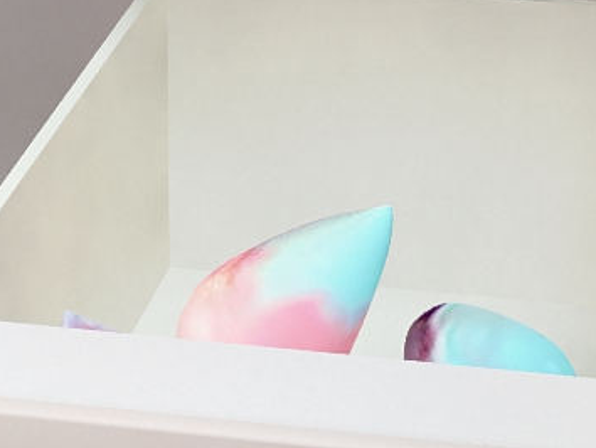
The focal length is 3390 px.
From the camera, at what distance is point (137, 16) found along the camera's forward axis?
4.817ft

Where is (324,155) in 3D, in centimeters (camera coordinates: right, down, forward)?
(1.2, -3.1, 153.8)

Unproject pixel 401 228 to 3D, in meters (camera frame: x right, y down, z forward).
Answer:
(0.047, 0.002, 1.545)

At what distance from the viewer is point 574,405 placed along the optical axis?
110.1 centimetres

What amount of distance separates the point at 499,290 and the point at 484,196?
0.047 m

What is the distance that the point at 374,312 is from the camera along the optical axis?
1.533 metres

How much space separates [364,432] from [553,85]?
0.448 metres

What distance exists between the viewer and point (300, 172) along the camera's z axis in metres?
1.544

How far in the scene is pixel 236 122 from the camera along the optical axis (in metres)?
1.540

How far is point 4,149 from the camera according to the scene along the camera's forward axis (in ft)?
6.015

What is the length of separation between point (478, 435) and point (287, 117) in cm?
47.2

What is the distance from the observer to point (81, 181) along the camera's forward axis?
1.396m

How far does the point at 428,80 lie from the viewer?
1.513 meters

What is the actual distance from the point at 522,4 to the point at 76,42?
37.7 cm

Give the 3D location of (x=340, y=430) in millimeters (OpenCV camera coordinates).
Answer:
(14, 66, 1084)

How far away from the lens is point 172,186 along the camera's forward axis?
5.116 feet
